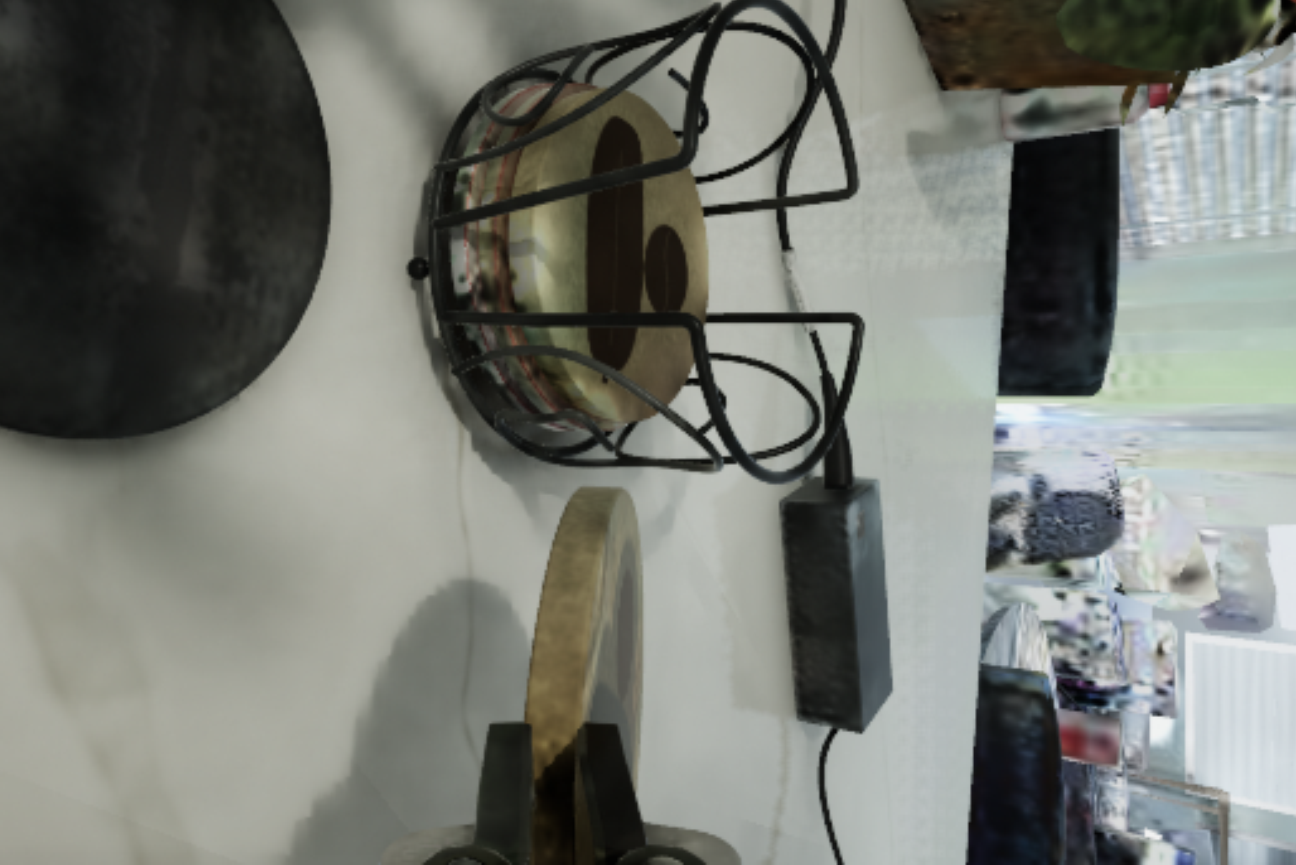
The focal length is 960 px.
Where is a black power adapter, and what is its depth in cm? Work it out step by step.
Location: (856, 606)
Edges: (829, 489), (844, 731)
Size in the image = √((844 − 829)² + (731 − 489)²) = 242 px
True size ≈ 11.2 cm
Depth = focal length × true size ÷ size in the image = 960 × 11.2 ÷ 242 = 44.4 cm
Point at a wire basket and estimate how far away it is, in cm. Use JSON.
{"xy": [694, 94], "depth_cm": 20.3}
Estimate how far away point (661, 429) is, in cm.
35.6
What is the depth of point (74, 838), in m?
0.181
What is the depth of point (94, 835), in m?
0.184
